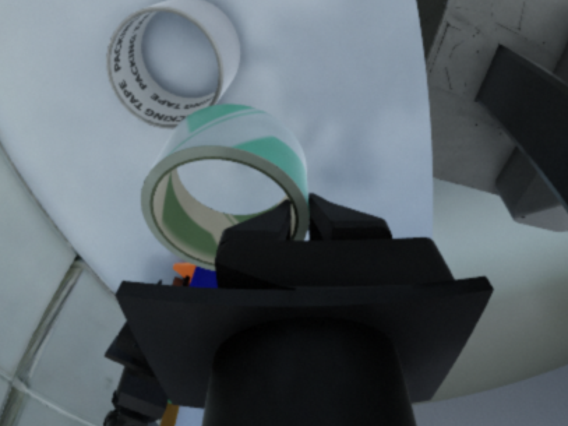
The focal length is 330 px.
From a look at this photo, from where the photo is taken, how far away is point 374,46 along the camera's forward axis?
8.03 inches

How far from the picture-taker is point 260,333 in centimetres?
8.0

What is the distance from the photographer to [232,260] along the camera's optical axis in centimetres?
9.7

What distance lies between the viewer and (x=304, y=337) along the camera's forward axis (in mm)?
76

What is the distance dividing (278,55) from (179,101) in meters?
0.08

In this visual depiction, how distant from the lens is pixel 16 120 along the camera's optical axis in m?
0.27

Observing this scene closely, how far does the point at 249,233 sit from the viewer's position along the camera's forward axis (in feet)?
0.34

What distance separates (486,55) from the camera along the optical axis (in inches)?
18.51

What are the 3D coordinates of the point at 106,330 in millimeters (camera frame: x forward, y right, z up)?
(436, -265, -183)

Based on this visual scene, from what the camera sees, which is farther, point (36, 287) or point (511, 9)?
point (511, 9)

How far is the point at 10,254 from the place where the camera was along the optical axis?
1.002 feet

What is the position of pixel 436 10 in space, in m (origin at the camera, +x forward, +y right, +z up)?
(0.464, 0.269, 0.347)

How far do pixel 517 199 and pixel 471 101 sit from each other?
0.22m

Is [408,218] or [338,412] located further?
[408,218]

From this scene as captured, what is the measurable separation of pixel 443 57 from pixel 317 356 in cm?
57.6

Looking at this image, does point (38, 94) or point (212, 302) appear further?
point (38, 94)

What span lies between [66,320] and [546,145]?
26.55 inches
